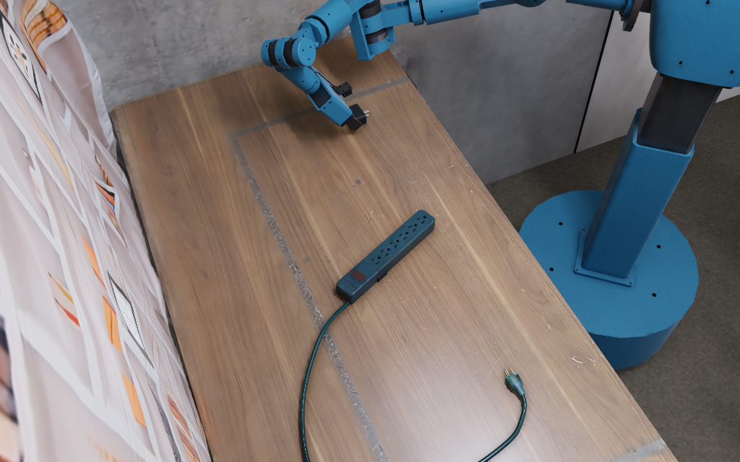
What's the straight distance from the blue-teal power strip at [416, 224] over to point [590, 411]?
=> About 0.50 meters
Length of the straight line joining point [586, 227] and point [561, 286]?
=> About 0.25 meters
Is it point [561, 286] or point [555, 366] that's farther from the camera?
=> Point [561, 286]
If I'm looking through this camera, how far away is the blue-teal power strip at [416, 224]?
=> About 1.42 meters
Now determine: point [586, 227] or point [231, 397], which is farther from the camera?
=> Point [586, 227]
distance point [231, 397] and point [555, 366]
=> About 0.61 meters
